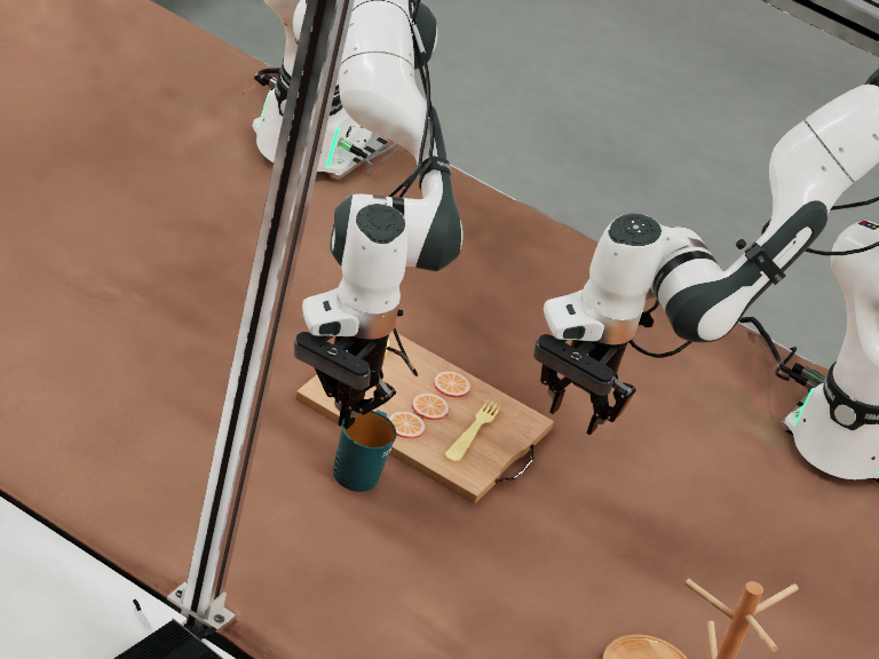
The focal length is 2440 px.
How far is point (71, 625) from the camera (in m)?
3.281
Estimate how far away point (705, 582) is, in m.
3.557
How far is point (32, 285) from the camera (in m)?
3.821
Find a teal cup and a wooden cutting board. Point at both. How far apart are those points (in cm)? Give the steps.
Teal cup: pixel (355, 453), depth: about 352.5 cm
Wooden cutting board: pixel (461, 478), depth: about 361.5 cm
Offset across the image: about 16.6 cm
Depth offset = 361.5 - 352.5 = 9.0 cm
Total distance = sqrt(offset across the image^2 + depth offset^2) = sqrt(16.6^2 + 9.0^2) = 18.9 cm
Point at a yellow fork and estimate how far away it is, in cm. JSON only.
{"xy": [485, 418], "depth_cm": 372.6}
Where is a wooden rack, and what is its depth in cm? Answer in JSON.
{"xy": [751, 594], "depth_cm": 312.2}
